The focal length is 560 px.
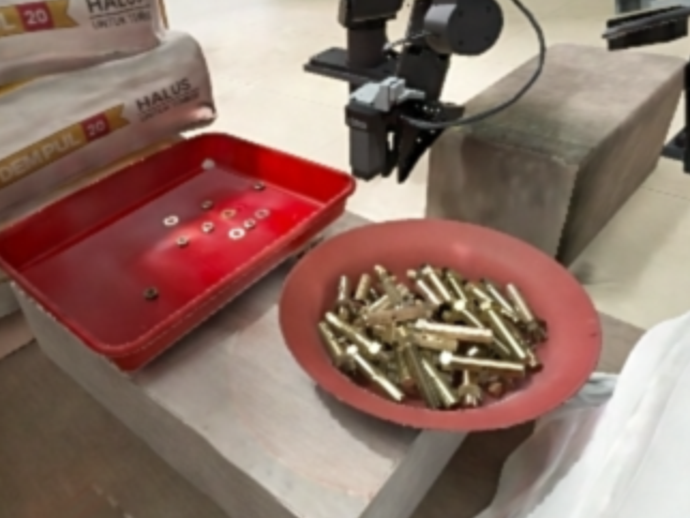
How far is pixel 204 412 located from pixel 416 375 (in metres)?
0.156

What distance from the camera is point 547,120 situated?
0.779m

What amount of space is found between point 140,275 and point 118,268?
2.8 centimetres

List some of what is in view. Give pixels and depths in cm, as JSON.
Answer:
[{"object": "red tray", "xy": [88, 245], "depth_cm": 57.4}]

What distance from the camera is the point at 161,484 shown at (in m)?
0.473

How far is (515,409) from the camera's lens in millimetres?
376

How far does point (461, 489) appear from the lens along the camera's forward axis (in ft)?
1.593

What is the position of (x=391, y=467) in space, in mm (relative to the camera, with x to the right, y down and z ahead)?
(23, 135, 382)

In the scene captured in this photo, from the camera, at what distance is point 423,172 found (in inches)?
41.41

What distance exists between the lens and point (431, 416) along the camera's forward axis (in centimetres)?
37.1

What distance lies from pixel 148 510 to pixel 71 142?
1.204 feet

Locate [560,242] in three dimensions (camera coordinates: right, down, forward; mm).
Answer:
(252, -23, 769)

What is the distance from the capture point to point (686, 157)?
0.460 metres

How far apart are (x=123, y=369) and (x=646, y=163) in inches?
33.47

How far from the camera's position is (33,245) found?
0.541 metres
